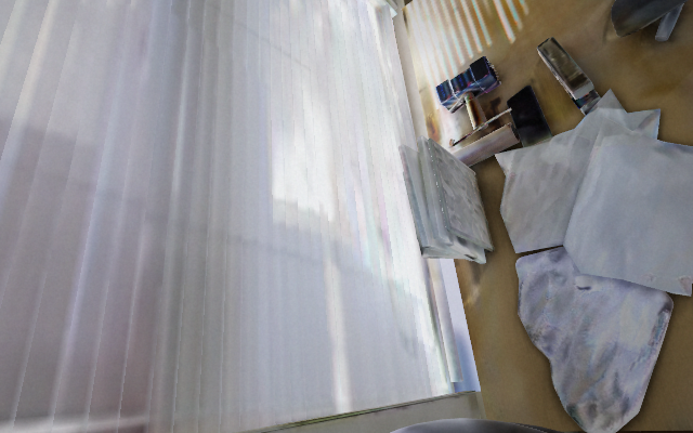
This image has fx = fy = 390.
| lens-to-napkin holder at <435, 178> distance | 57.3 cm |
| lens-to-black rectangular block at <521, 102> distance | 67.4 cm |
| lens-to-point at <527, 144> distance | 64.9 cm |
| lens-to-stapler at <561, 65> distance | 60.5 cm |
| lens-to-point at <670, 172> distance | 50.5 cm |
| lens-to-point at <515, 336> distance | 59.9 cm |
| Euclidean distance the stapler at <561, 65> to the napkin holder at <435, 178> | 27.1 cm |
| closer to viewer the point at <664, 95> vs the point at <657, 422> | the point at <657, 422> |
